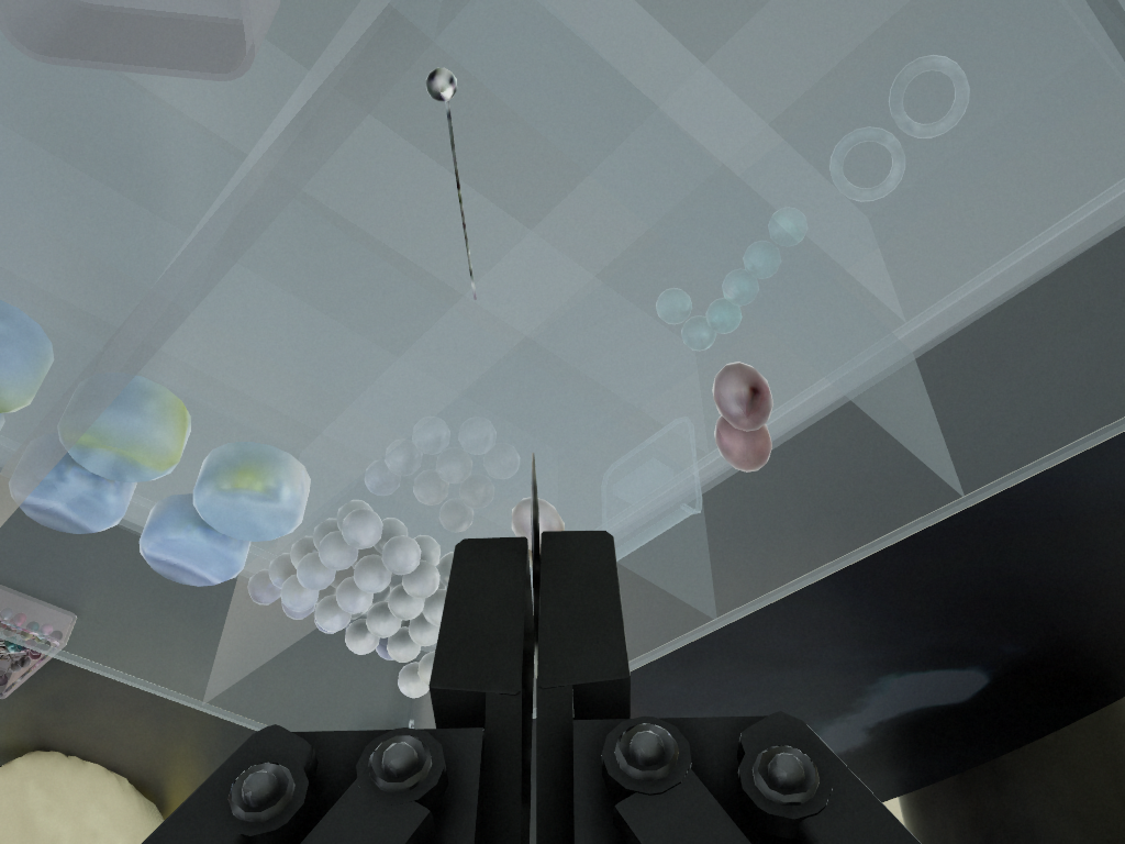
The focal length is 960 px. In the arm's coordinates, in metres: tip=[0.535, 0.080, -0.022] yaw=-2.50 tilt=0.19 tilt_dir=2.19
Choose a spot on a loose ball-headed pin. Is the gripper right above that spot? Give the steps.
Loose ball-headed pin: pixel (441, 78)
Going straight down, the gripper lands at: (547, 200)
Gap right in the picture: about -0.014 m
Gap up in the picture: about 0.023 m
Picture right, in the arm's axes = (cos(yaw), sin(yaw)) = (cos(-2.50), sin(-2.50)) = (-0.801, -0.598)
Picture up, in the arm's axes = (-sin(yaw), cos(yaw)) = (0.598, -0.801)
Move = gap right * picture right + gap up * picture up = -0.014 * (-0.801, -0.598) + 0.023 * (0.598, -0.801) = (0.025, -0.010) m
New position = tip + move = (0.535, 0.080) + (0.025, -0.010) = (0.560, 0.070) m
Length of the move = sqrt(0.025^2 + (-0.010)^2) = 0.027 m
Lined up (within 0.02 m)? 0.027 >= 0.02, so no
